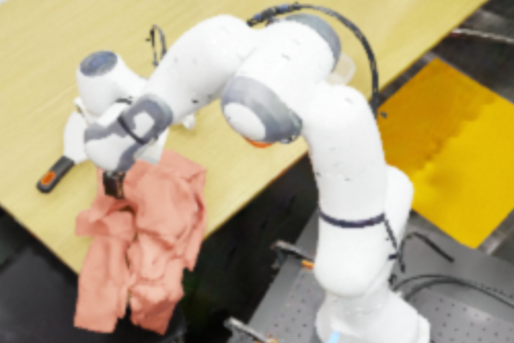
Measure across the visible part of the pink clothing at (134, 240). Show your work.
Physical span ≈ 23.5 cm
Edges: (92, 239), (201, 243)
Apparent span = sqrt((201 - 92)^2 + (243 - 239)^2) = 109 px
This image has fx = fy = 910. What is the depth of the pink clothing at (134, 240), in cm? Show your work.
Distance = focal length * physical span / apparent span = 910 * 23.5 / 109 = 196.2 cm
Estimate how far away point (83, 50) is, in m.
2.31
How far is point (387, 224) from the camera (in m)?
1.45
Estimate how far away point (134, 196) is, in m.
1.90
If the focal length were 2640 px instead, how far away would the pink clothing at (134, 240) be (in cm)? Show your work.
Distance = focal length * physical span / apparent span = 2640 * 23.5 / 109 = 569.2 cm
